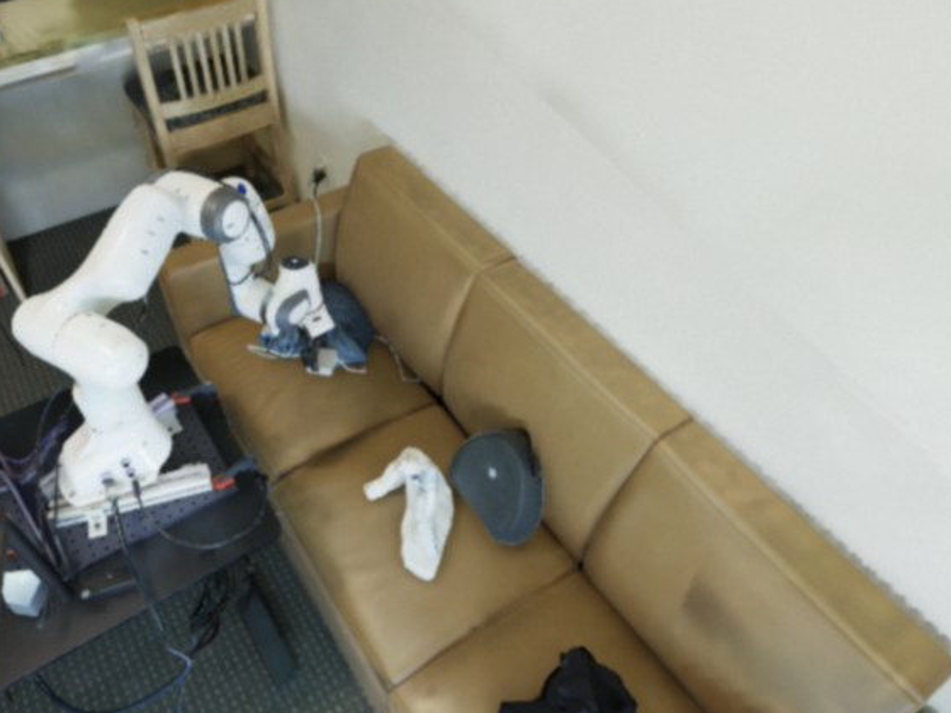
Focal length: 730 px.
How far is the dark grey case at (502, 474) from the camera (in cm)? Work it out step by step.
True span: about 24.4 cm
Edges: (474, 436), (538, 522)
Span in the image = sqrt((538 - 474)^2 + (522 - 436)^2) = 107 px
Distance from the camera = focal length * true span / span in the image = 730 * 24.4 / 107 = 166.5 cm
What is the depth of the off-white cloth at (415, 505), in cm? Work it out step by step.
True span: about 24.5 cm
Edges: (392, 461), (441, 553)
Span in the image = sqrt((441 - 392)^2 + (553 - 461)^2) = 104 px
Distance from the camera = focal length * true span / span in the image = 730 * 24.5 / 104 = 172.0 cm
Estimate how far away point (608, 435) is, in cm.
152.6
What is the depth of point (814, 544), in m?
1.30
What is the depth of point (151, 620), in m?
2.06
